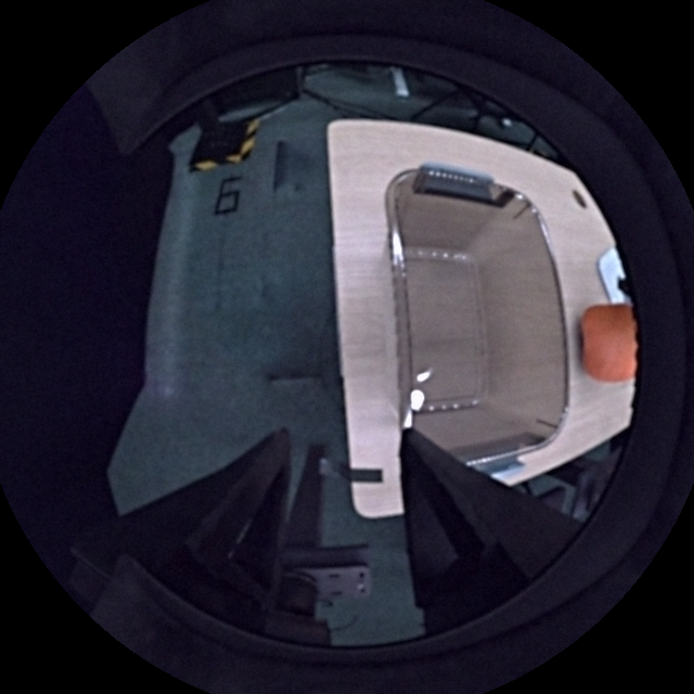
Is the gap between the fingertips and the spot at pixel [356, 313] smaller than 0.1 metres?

No

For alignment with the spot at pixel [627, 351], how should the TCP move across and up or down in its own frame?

Right 0.382 metres, down 0.013 metres

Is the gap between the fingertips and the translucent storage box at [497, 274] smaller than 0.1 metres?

No

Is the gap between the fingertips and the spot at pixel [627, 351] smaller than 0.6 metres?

Yes

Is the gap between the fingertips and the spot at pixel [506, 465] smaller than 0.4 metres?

Yes

